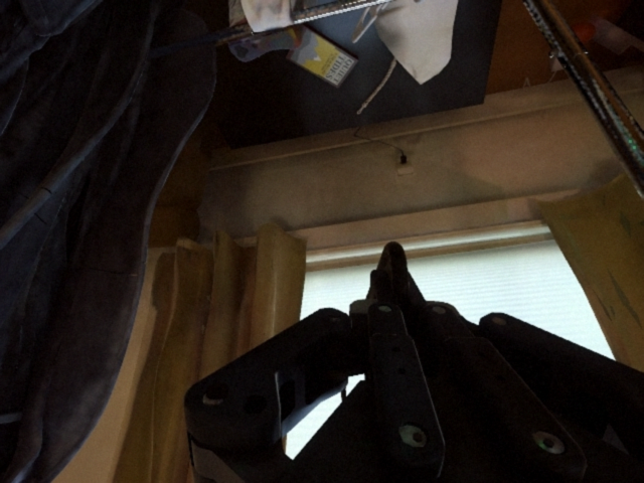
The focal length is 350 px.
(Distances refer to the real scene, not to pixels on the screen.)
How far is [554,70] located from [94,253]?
1.815 meters

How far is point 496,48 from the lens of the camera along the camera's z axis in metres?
1.445

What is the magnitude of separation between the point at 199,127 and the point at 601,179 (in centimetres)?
157.4

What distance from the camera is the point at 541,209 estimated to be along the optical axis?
1.145m

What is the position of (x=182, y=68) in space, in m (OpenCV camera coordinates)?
(-0.228, -0.282, 0.567)

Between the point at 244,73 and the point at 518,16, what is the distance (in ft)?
3.596

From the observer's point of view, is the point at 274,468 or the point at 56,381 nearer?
the point at 274,468

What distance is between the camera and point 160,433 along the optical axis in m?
0.944

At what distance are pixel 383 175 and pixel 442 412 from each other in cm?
155.5

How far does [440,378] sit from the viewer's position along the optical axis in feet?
0.303

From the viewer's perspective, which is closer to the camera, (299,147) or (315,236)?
(315,236)

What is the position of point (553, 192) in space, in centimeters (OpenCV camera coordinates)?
(86.8, -18.3, 129.9)

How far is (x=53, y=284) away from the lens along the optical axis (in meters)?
0.453

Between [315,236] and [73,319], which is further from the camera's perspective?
[315,236]

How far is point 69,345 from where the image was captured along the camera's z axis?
429mm

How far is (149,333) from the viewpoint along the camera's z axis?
49.01 inches

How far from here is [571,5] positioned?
1.307 m
